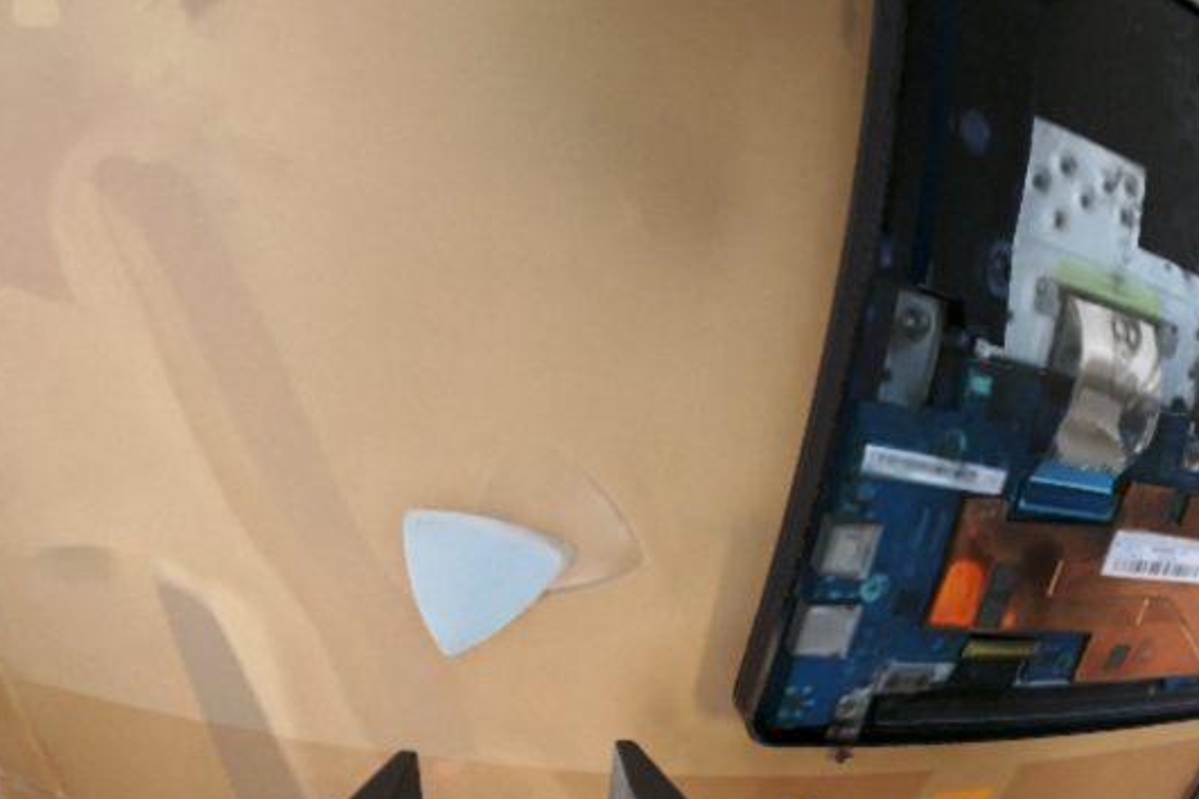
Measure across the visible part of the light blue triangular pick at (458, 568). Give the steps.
Real span ≈ 3.1 cm
Edges: (413, 591), (532, 532)
Span in the image = √((532 − 413)² + (591 − 532)²) = 133 px
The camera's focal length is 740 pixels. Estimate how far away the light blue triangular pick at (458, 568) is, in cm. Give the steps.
Depth = focal length × real span ÷ span in the image = 740 × 3.1 ÷ 133 = 17.2 cm
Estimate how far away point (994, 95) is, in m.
0.110
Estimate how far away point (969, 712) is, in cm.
16.4
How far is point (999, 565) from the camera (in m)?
0.147
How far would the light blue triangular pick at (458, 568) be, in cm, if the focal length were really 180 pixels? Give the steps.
Depth = focal length × real span ÷ span in the image = 180 × 3.1 ÷ 133 = 4.2 cm
